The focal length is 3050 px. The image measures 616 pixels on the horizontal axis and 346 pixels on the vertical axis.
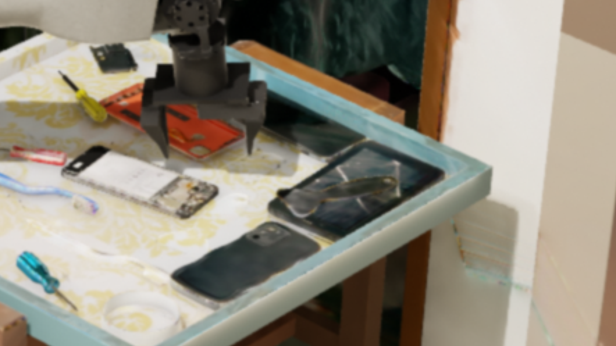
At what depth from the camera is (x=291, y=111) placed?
3.494 meters

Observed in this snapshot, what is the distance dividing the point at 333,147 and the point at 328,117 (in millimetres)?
81

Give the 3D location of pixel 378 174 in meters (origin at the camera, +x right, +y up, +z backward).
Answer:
(0.079, -0.002, -3.377)

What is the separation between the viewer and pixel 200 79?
10.680 feet

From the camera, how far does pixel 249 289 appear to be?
3.158 meters

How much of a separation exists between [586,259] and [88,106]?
23.71 inches

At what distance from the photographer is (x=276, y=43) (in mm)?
3765

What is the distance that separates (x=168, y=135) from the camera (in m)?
3.445

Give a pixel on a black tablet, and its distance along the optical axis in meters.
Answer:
(331, 225), 3.277 meters

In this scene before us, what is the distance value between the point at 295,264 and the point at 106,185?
0.257 meters

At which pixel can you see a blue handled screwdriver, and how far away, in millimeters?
[34, 264], 3158 millimeters

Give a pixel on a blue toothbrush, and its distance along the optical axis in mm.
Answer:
(85, 204), 3290 mm

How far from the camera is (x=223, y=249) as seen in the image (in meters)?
3.223

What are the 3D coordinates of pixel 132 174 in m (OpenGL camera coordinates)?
(-0.193, -0.002, -3.353)

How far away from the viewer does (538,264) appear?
3.343 meters

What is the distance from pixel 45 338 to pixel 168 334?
12.7 cm

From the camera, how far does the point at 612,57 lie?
316.7cm
